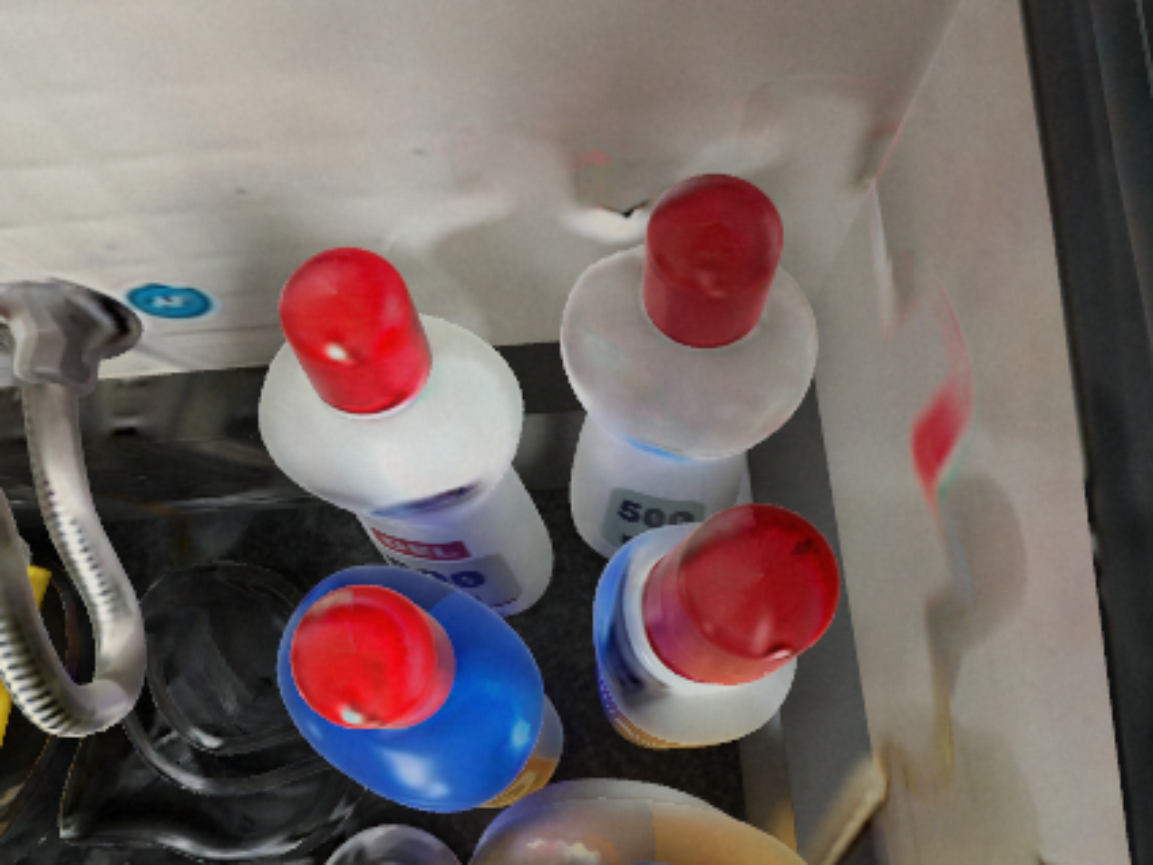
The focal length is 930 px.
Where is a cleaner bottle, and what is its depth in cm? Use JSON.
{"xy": [721, 640], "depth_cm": 16.1}
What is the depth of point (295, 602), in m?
0.387
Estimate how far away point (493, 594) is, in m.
0.351
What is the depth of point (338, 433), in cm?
21.4
